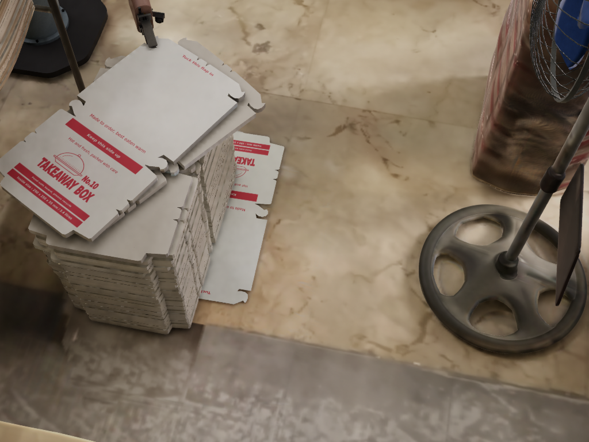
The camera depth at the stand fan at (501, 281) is 2.43 m.
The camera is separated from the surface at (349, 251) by 2.56 m.
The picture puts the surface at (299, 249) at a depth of 2.57 m.
